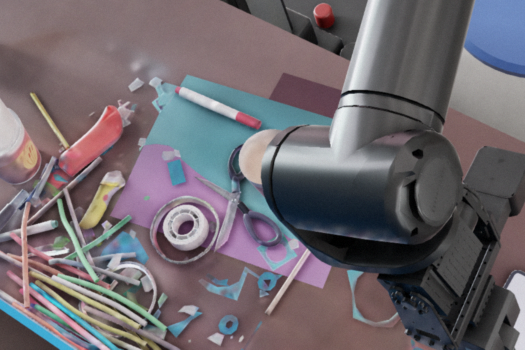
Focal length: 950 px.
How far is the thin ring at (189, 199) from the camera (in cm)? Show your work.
True size ≈ 8.6 cm
Opposite edges: (154, 249), (214, 209)
Size in pixels = √((214 − 154)² + (249 − 209)²) = 72 px
Distance from the camera = focal length × true size / size in pixels = 950 × 8.6 / 72 = 113.5 cm
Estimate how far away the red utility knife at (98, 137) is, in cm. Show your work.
True size ≈ 10.2 cm
Opposite edges: (66, 172), (120, 114)
Size in pixels = √((120 − 66)² + (172 − 114)²) = 79 px
Distance from the camera = focal length × true size / size in pixels = 950 × 10.2 / 79 = 122.7 cm
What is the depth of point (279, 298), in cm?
110.1
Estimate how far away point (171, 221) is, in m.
1.157
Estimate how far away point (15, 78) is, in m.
1.332
